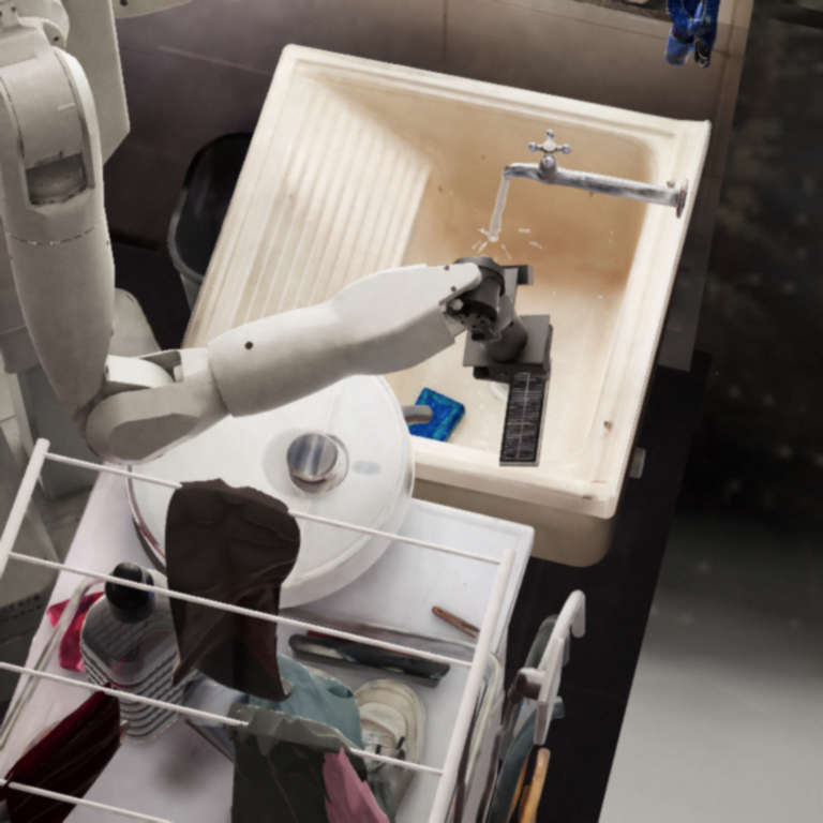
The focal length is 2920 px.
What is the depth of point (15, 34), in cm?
317.5
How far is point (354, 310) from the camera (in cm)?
339.6
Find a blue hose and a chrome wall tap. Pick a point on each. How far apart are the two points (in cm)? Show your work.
Blue hose: pixel (698, 20), depth ≈ 349.7 cm
Chrome wall tap: pixel (630, 192), depth ≈ 355.9 cm
Offset across the image ≈ 21.5 cm
Depth offset = 355.9 - 349.7 = 6.2 cm
Total distance = sqrt(offset across the image^2 + depth offset^2) = sqrt(21.5^2 + 6.2^2) = 22.4 cm
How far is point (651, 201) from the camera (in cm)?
356.2
